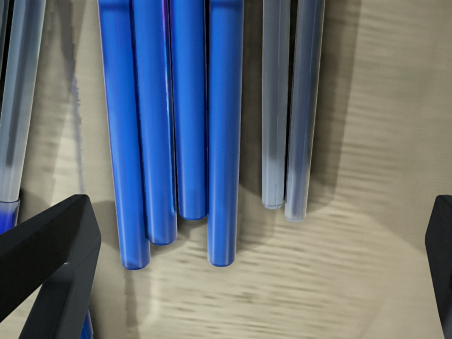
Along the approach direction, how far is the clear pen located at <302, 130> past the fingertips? approximately 0.061 m
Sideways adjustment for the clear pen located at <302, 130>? 0.013 m right
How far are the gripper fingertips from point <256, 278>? approximately 0.087 m
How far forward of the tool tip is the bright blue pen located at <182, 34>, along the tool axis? approximately 0.072 m
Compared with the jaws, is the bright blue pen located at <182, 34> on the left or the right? left
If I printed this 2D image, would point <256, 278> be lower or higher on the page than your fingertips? lower
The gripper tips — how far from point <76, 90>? approximately 0.102 m
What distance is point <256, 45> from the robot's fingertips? approximately 0.082 m
